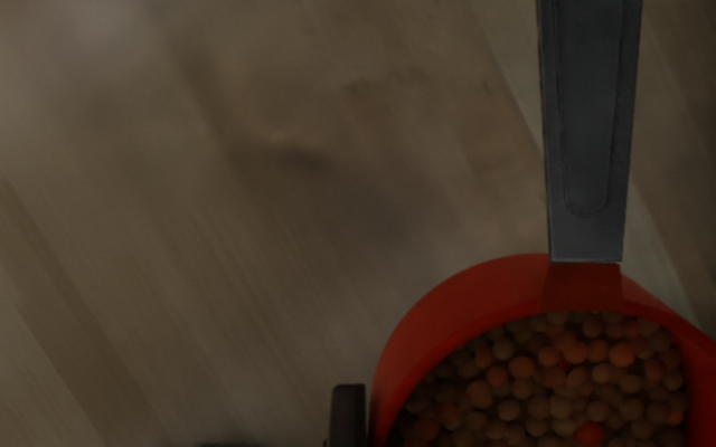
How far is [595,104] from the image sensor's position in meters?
0.12

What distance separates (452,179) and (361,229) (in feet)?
0.13

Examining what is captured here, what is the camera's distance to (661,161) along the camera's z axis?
0.938 ft

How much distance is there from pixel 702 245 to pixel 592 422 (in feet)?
0.52

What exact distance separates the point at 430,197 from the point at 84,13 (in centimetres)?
14.5

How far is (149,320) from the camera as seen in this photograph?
30.4cm

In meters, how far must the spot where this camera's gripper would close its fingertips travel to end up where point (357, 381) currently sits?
0.15

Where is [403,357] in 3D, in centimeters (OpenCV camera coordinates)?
(0.9, 2.5, 14.3)

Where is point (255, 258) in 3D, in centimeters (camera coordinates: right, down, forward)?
(-4.0, 1.4, 29.7)

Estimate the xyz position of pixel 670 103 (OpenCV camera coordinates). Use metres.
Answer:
(0.116, -0.044, 0.281)

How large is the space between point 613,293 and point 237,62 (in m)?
0.19

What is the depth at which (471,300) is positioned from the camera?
0.14 meters

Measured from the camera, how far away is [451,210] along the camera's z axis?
29.1 centimetres

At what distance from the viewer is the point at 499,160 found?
287 mm

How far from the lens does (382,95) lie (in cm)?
28.3

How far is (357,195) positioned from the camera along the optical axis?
29.1cm

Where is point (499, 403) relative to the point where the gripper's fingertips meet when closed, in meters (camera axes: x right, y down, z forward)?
(-0.008, -0.001, -0.003)

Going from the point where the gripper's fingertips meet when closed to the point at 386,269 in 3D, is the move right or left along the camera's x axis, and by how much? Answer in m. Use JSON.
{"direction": "left", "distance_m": 0.027}

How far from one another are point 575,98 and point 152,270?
0.21 metres

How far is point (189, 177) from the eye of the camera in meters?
0.29

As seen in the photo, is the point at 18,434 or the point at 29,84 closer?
the point at 29,84

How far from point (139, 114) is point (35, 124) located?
40 mm

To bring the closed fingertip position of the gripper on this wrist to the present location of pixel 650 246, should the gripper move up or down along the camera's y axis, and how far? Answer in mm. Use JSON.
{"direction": "up", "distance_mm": 31}

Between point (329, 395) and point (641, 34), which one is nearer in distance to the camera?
point (641, 34)

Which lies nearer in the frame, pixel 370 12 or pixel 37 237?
pixel 370 12
